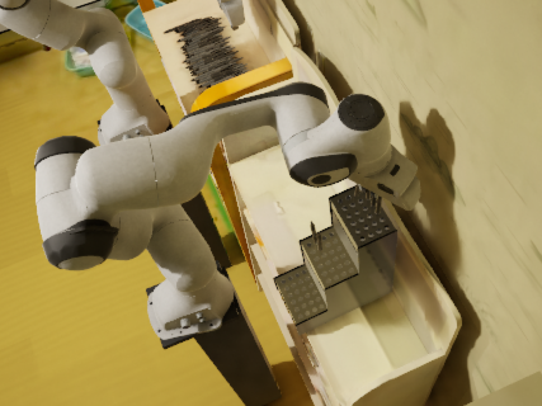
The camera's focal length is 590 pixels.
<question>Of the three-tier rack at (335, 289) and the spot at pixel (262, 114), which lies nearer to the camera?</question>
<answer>Closer: the spot at pixel (262, 114)</answer>
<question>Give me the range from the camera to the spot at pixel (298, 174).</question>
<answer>Depth: 945 mm.</answer>
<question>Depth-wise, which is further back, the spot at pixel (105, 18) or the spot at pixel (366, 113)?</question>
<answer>The spot at pixel (105, 18) is farther.</answer>
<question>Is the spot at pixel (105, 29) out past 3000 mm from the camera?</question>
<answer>No.</answer>
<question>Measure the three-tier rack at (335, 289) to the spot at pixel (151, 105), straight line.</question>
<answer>Just about 804 mm.</answer>
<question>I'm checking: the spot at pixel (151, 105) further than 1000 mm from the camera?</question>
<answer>Yes.</answer>
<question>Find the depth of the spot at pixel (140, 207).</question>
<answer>The depth is 892 mm.</answer>
